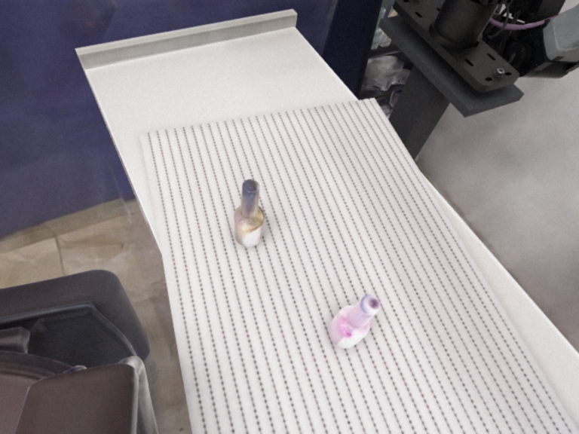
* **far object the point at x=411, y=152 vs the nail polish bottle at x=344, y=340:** point at x=411, y=152
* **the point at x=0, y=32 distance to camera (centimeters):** 67
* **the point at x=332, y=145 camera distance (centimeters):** 42
